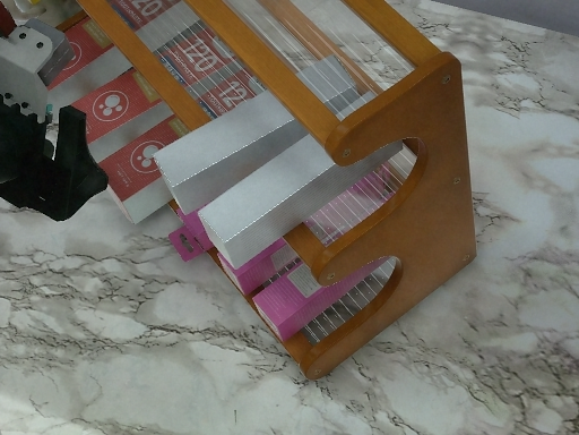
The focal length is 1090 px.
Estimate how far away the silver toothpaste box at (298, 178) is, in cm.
88.2
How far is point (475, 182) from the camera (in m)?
1.04
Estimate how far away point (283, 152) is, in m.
0.85
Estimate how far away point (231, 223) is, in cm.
82.3
